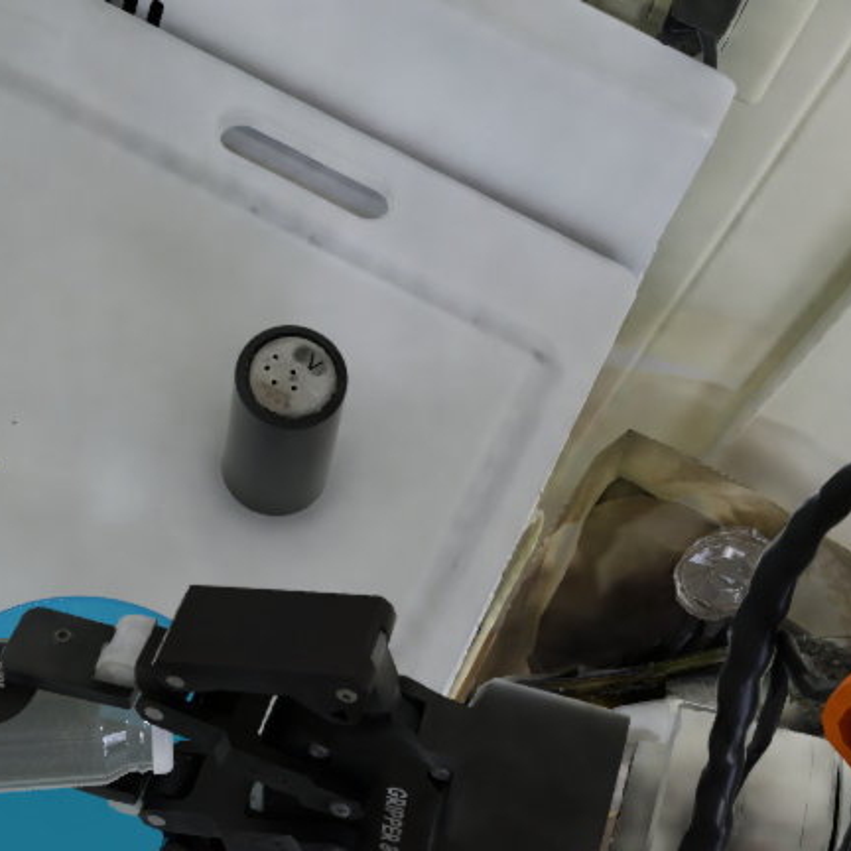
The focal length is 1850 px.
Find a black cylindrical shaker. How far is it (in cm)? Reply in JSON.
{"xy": [284, 367], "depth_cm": 62.4}
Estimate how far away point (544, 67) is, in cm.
73.7
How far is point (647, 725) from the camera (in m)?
0.922
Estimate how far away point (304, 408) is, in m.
0.621
